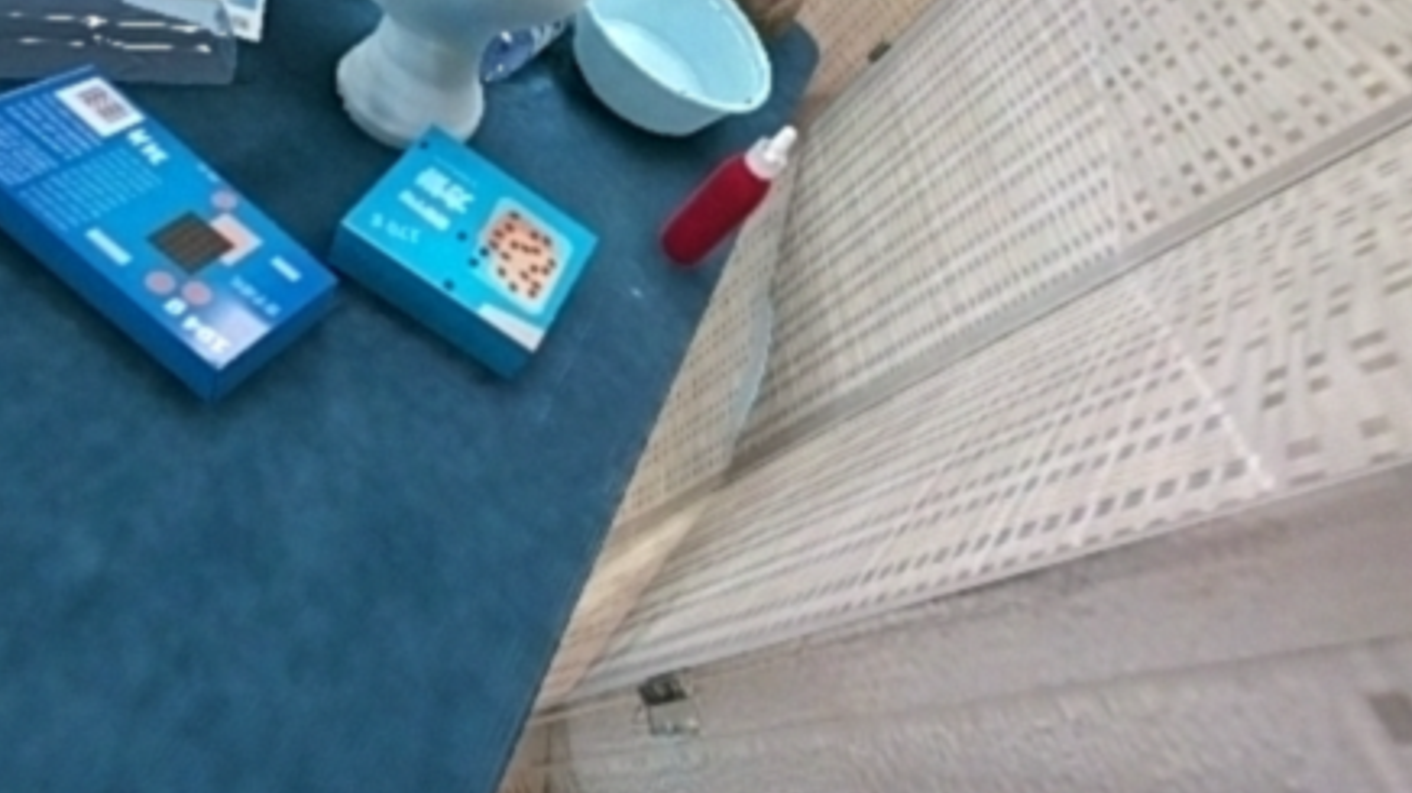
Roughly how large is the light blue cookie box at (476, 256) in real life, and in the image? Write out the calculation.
Physical size ≈ 16.3 cm
Endpoints: (373, 188), (556, 309)
Apparent size = √((556 - 373)² + (309 - 188)²) = 219 px
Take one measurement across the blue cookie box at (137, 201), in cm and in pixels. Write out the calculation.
Physical size ≈ 11.0 cm
Endpoints: (68, 281), (186, 146)
Apparent size = √((186 - 68)² + (281 - 146)²) = 179 px
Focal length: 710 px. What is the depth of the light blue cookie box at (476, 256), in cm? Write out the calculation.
Distance = focal length × physical size / apparent size = 710 × 16.3 / 219 = 52.8 cm
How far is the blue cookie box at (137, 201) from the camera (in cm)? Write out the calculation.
Distance = focal length × physical size / apparent size = 710 × 11.0 / 179 = 43.6 cm
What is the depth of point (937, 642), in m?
0.27
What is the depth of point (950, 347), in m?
0.77
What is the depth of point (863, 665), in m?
0.29
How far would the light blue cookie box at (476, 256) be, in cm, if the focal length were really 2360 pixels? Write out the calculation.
Distance = focal length × physical size / apparent size = 2360 × 16.3 / 219 = 175.7 cm
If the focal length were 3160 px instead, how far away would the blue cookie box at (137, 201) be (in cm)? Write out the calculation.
Distance = focal length × physical size / apparent size = 3160 × 11.0 / 179 = 194.2 cm
